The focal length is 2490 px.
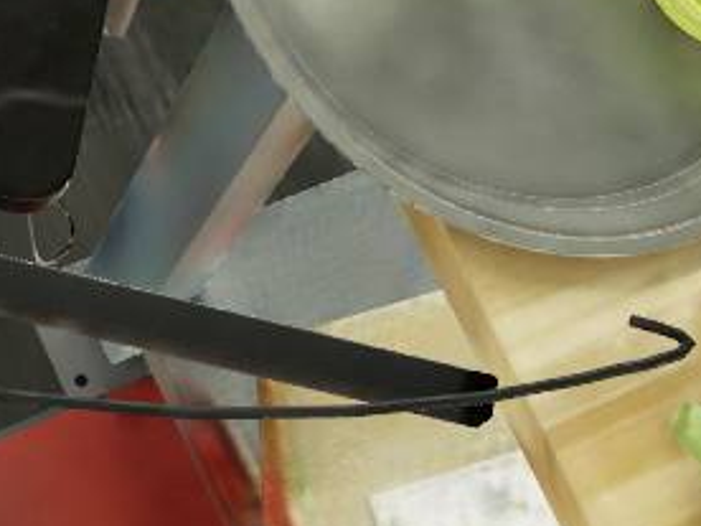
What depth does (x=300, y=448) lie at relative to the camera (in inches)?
64.21

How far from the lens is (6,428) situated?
1.857 metres

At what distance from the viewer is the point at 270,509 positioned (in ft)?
5.295

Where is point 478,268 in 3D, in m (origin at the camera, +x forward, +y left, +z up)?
(1.160, -0.060, -0.002)

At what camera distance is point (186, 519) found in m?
1.870

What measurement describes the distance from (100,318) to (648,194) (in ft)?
1.566

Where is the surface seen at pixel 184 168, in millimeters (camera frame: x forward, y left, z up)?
(1547, 102, 58)

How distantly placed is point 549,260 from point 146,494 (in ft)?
2.493

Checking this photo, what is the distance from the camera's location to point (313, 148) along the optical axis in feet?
6.501

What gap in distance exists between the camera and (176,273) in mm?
1662

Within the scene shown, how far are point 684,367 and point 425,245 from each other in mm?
136

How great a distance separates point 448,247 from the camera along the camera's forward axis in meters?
1.164

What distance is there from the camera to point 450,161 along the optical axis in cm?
117.0

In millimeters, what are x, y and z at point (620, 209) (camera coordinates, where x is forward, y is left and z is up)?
(1177, -128, 25)

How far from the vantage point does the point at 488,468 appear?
1657 millimetres

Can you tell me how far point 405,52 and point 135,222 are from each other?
537 millimetres
